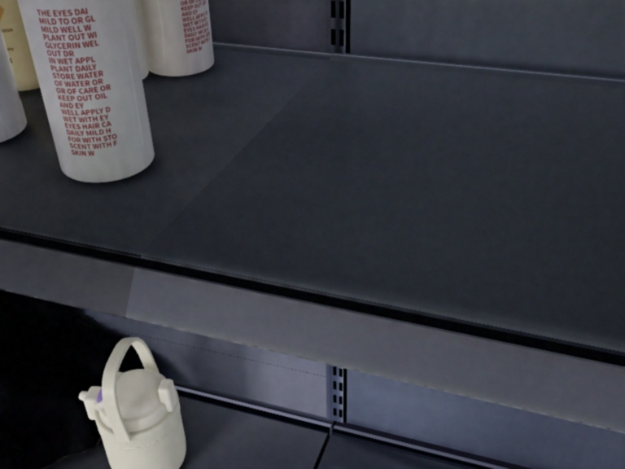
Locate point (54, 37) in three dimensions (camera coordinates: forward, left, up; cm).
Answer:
(35.0, 13.9, 10.6)

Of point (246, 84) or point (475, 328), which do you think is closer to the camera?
point (475, 328)

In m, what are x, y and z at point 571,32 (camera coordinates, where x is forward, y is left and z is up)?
(0.530, -0.211, 0.164)

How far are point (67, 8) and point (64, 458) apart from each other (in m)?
0.66

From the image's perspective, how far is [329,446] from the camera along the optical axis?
83.4 centimetres

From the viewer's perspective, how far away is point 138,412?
73.0 cm

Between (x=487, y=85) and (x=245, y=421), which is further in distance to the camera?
(x=245, y=421)

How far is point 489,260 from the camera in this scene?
0.33 m

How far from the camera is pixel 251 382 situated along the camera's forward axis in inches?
34.83

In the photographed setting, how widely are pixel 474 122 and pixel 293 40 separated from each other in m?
0.22

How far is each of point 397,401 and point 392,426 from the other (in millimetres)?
46

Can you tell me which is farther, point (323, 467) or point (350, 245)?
point (323, 467)

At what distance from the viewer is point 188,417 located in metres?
0.88

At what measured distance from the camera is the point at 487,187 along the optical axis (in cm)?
38.8

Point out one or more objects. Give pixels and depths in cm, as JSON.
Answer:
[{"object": "cream thermos flask", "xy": [148, 411], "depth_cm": 73.5}, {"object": "white pump bottle", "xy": [97, 59], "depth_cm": 36.0}]

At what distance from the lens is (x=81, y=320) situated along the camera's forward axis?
0.91m

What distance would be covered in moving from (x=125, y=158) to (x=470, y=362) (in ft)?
0.78

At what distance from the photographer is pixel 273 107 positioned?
494mm
